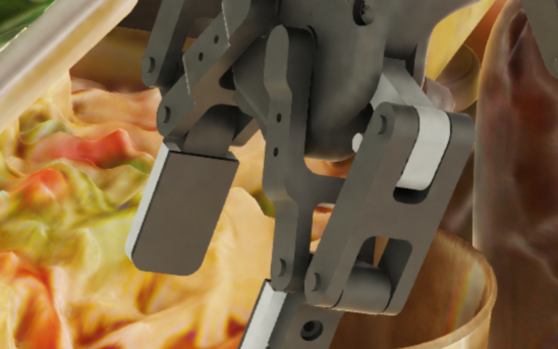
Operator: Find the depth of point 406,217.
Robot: roughly 1.05 m
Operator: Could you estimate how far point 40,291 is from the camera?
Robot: roughly 1.53 m
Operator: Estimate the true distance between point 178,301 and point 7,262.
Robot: roughly 0.07 m
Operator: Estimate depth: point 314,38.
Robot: roughly 1.08 m
